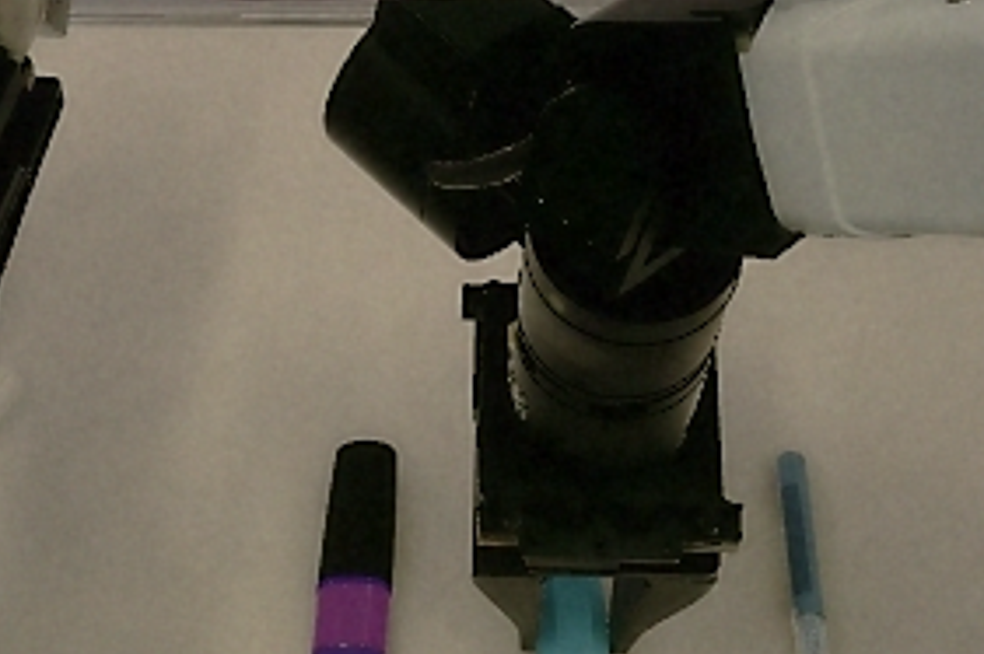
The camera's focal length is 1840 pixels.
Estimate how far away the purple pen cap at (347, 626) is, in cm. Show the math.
Actual size ≈ 2.6 cm
Endpoints: (315, 623), (387, 630)
Size in pixels = sqrt((387 - 315)^2 + (630 - 623)^2) = 72 px
Depth = focal length * actual size / size in pixels = 1840 * 2.6 / 72 = 66.4 cm
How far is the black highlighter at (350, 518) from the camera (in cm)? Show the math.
Actual size ≈ 2.6 cm
Endpoints: (326, 516), (395, 524)
Size in pixels = sqrt((395 - 326)^2 + (524 - 516)^2) = 69 px
Depth = focal length * actual size / size in pixels = 1840 * 2.6 / 69 = 69.3 cm
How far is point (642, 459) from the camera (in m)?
0.546
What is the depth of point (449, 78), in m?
0.484
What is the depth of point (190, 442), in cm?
73.9
